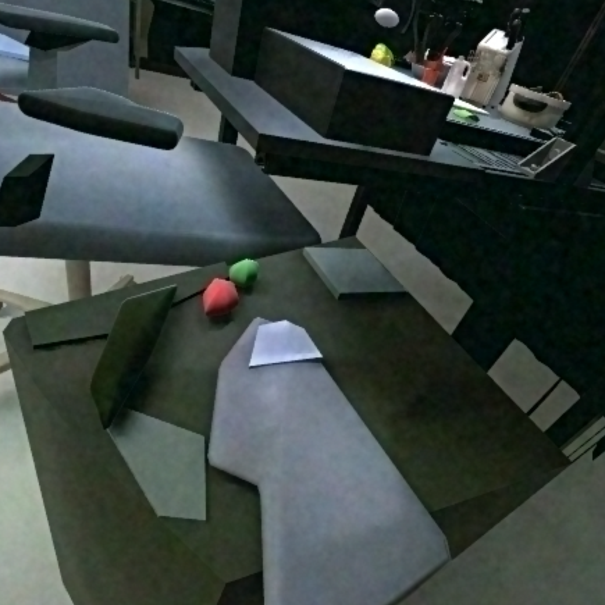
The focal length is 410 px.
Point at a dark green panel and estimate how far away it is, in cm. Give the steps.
Position in the image: (118, 360)
Endpoints: (105, 343), (148, 360)
Apparent span = √((148 - 105)² + (360 - 343)²) = 46 px
True span ≈ 3.6 cm
Depth = focal length × true span / apparent span = 410 × 3.6 / 46 = 32.1 cm
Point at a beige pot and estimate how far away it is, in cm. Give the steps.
Position in the image: (534, 109)
Endpoints: (504, 100), (560, 119)
Apparent span = √((560 - 504)² + (119 - 100)²) = 59 px
True span ≈ 10.8 cm
Depth = focal length × true span / apparent span = 410 × 10.8 / 59 = 75.1 cm
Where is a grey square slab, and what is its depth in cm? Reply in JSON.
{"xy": [337, 267], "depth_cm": 55.5}
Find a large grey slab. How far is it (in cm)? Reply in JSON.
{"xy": [323, 541], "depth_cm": 25.5}
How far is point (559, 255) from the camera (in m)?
0.427
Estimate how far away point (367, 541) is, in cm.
26.4
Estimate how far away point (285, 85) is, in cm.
23.8
